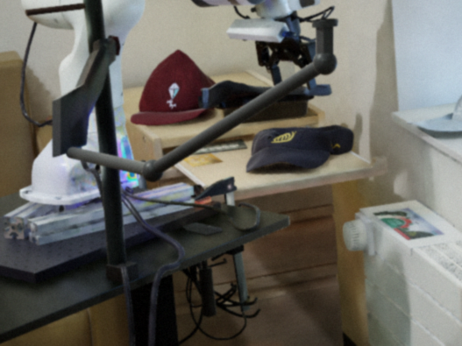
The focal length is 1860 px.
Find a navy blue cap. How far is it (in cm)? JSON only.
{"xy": [295, 148], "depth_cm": 384.7}
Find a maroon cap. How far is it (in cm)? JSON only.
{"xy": [174, 99], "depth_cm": 420.1}
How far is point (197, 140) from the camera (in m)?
2.555
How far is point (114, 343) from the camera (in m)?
3.904
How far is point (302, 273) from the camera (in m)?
4.178
